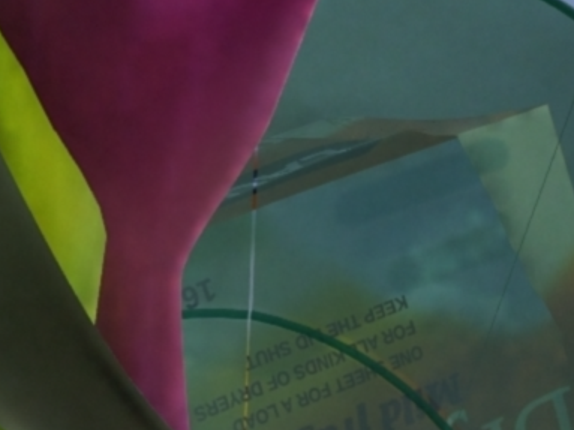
How far does the spot at x=251, y=98 lie from the point of view of this shot? A rough figure will do.
10 cm.
What distance separates the spot at x=0, y=273 from the camera? A rough figure will do.
9 cm.
farther from camera: the spot at x=87, y=162 or the spot at x=125, y=301?
The spot at x=125, y=301.
Is the gap between the camera and the spot at x=59, y=183 smaller than 4 cm?
No.
Let me know the depth of the spot at x=35, y=309. A rough figure will do.
9 cm.
I need the actual distance from the spot at x=35, y=309 to the spot at x=251, y=98, not the on-screen one. A rough figure will do.
3 cm.
